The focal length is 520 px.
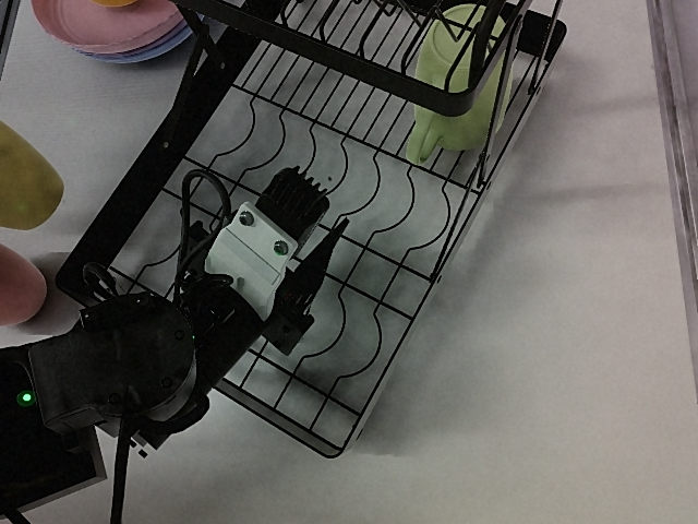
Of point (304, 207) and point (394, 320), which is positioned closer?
point (304, 207)

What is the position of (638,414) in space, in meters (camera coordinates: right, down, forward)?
(0.233, 0.122, 0.419)

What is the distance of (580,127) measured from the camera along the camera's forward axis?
19.31 inches

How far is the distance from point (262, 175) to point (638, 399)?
1.281 feet

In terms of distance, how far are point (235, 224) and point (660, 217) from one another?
0.376 m

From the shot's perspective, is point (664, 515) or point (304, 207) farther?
point (664, 515)

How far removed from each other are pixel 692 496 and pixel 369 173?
37.6cm

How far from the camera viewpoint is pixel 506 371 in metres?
0.442

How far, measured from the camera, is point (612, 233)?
0.460m

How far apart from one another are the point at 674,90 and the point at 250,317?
463 mm

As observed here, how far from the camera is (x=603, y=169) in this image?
0.477 metres

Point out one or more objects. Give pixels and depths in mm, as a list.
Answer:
- blue plate (156,52): 556 mm
- purple plate (169,35): 544 mm

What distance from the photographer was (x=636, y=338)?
0.434 m

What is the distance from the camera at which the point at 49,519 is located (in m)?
0.462

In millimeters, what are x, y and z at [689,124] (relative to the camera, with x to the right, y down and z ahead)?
(323, -130, 495)

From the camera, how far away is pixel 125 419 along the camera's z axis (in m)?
0.225

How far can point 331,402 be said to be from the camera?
0.455 m

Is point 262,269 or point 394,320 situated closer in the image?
point 262,269
